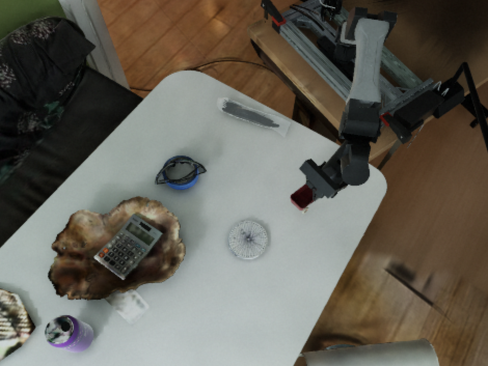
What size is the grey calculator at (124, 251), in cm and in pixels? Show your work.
Physical size ≈ 14.2 cm
Edges: (109, 268), (150, 224)
Size in pixels = √((150 - 109)² + (268 - 224)²) = 60 px
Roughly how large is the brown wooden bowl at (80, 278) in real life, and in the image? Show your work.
Physical size ≈ 29.1 cm
Edges: (53, 263), (178, 233)
Size in pixels = √((178 - 53)² + (263 - 233)²) = 129 px
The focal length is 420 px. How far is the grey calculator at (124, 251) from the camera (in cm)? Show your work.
Depth = focal length · physical size / size in pixels = 420 · 14.2 / 60 = 99.4 cm
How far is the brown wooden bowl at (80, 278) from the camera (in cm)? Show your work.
Depth = focal length · physical size / size in pixels = 420 · 29.1 / 129 = 94.7 cm
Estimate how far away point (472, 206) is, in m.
2.04
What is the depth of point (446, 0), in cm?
152.6
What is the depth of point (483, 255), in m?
1.93
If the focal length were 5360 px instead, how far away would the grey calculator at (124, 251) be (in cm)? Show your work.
Depth = focal length · physical size / size in pixels = 5360 · 14.2 / 60 = 1268.5 cm
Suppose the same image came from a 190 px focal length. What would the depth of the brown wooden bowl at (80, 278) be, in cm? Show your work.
Depth = focal length · physical size / size in pixels = 190 · 29.1 / 129 = 42.9 cm
